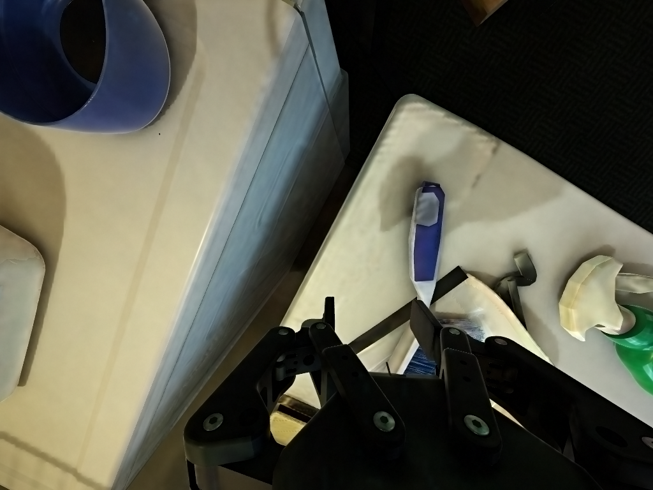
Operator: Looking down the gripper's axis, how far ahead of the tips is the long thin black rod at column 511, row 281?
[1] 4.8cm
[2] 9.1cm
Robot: [2] 9.1cm
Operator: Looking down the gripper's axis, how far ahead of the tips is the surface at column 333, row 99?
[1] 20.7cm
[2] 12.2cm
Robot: [1] 20.7cm
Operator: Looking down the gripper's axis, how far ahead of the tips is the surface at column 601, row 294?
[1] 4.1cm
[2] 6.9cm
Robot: [2] 6.9cm
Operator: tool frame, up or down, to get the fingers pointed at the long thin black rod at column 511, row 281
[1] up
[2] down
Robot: [2] down
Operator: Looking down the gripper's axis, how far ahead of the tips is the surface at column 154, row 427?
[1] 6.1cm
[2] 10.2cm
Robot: [2] 10.2cm
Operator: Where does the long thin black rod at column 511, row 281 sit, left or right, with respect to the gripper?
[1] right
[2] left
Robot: [1] right
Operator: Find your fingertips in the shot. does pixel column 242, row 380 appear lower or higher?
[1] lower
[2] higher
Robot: [1] lower
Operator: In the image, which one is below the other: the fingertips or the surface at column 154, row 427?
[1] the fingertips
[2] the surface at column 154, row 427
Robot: [2] the surface at column 154, row 427
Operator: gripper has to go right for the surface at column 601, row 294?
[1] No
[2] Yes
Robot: [2] Yes
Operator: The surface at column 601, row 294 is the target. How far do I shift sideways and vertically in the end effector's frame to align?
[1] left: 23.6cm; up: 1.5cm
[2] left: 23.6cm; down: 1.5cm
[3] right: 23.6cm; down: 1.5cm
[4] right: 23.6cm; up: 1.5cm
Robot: [3] right: 23.6cm; down: 1.5cm
